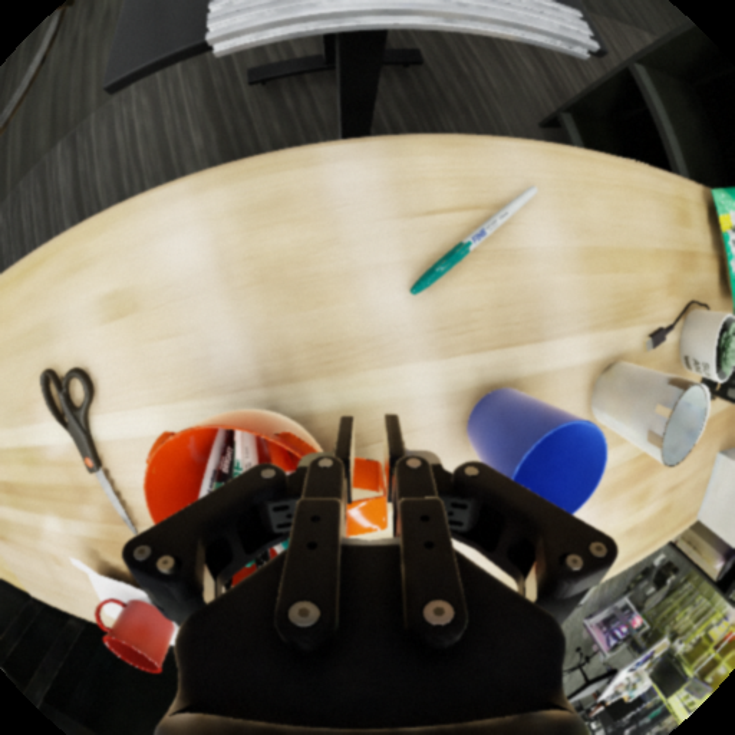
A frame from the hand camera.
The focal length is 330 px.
**Question:** How far sideways must you move the gripper to be aligned with the black scissors located at <81, 437>?
a) left: 27.8 centimetres b) right: 27.8 centimetres
**Answer:** a

**Question:** How far must the arm move sideways so the gripper is aligned with the spot at <605, 461>?
a) right: 15.2 centimetres b) left: 15.2 centimetres
**Answer:** a

**Question:** Estimate how much forward motion is left before the fingertips draw even with the black scissors located at <81, 437>.
a) 18.1 centimetres b) 6.1 centimetres c) 10.5 centimetres d) 3.6 centimetres
**Answer:** b

**Question:** what's the forward distance to the black cables located at <653, 340> from the fingertips along the approach axis
a) 5.1 centimetres b) 23.2 centimetres c) 10.9 centimetres d) 2.4 centimetres
**Answer:** c

